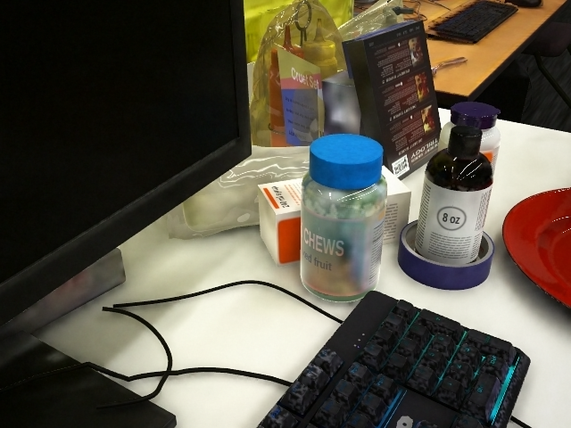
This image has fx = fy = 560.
<question>I want to know how far the dark bottle at (452, 181) is from the camera.
A) 136.9 cm
B) 28.0 cm
C) 47.6 cm
D) 80.7 cm</question>
<answer>C</answer>
<question>Which is nearest the camera out of point (382, 84) and the clear bottle at (333, 245)?
A) the clear bottle at (333, 245)
B) point (382, 84)</question>
<answer>A</answer>
<question>For the log: distance between point (86, 147) and the dark bottle at (452, 181)?
A) 19.2 cm
B) 30.0 cm</question>
<answer>B</answer>
<question>Depth reading at point (224, 352)?
A) 77.3 cm
B) 25.5 cm
C) 44.4 cm
D) 134.6 cm</question>
<answer>C</answer>
<question>Next: point (136, 348) or point (562, 240), which is closer to the camera?
A) point (562, 240)
B) point (136, 348)</question>
<answer>B</answer>
<question>Point (310, 269) and point (86, 147): which of them is farther from the lens?
A) point (86, 147)
B) point (310, 269)</question>
<answer>B</answer>
